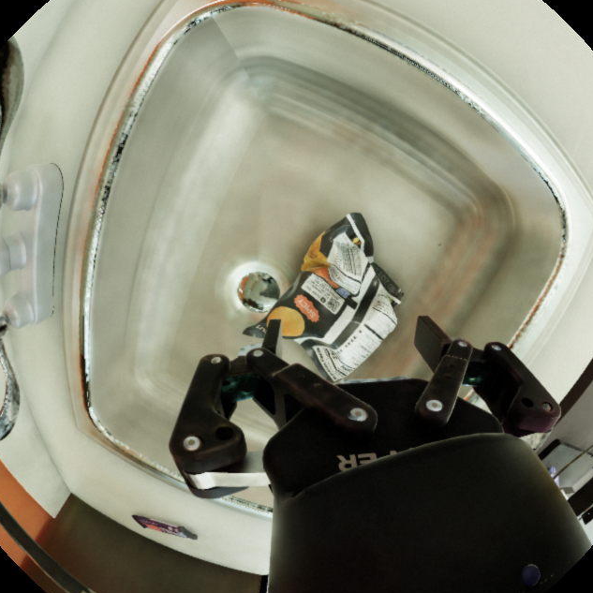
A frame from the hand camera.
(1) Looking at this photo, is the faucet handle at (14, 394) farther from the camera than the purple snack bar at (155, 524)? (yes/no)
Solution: no
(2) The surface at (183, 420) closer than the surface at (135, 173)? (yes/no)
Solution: yes
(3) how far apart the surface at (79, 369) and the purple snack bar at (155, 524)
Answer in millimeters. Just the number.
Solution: 381
